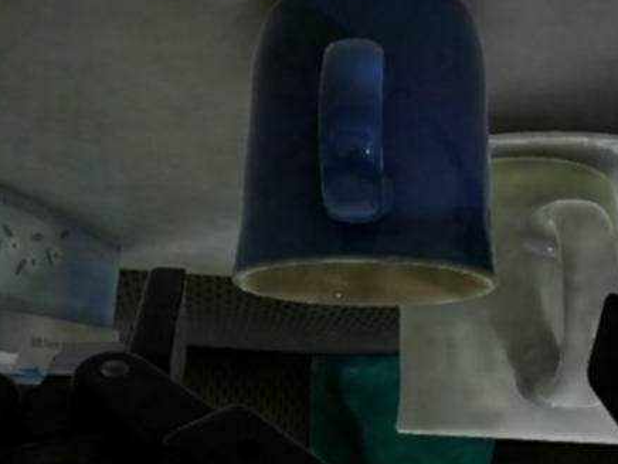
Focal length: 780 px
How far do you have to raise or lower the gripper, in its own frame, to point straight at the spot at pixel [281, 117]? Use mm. Move 36 millimetres up.
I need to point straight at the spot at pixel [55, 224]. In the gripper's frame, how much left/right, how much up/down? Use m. It's 0.134 metres left and 0.067 metres down.
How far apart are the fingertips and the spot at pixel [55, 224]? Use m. Estimated at 0.269 metres.
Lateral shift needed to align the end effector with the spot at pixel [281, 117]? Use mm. Approximately 23 millimetres left.
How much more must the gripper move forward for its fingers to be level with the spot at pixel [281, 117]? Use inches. About 0.6 inches.
